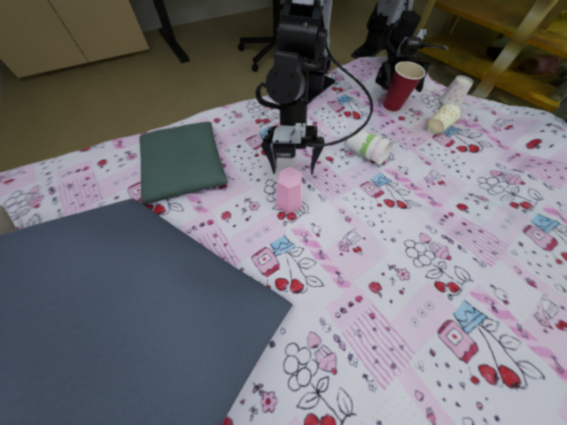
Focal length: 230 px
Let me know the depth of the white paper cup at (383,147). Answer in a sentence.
The camera is separated from the white paper cup at (383,147) by 23.5 in.
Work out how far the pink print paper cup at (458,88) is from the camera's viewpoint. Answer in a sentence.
The range from the camera to the pink print paper cup at (458,88) is 28.5 in.
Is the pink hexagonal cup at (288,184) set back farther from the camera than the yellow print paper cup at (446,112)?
no
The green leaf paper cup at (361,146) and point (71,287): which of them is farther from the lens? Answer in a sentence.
Of the pair the green leaf paper cup at (361,146) and point (71,287), the one farther out is the green leaf paper cup at (361,146).
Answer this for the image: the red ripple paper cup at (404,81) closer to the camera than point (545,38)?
yes
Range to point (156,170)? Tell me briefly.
Along the camera's viewing axis, point (156,170) is 20.8 in out.
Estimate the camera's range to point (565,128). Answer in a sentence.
From where the picture was taken, point (565,128) is about 25.4 in away.
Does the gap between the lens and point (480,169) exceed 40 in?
no
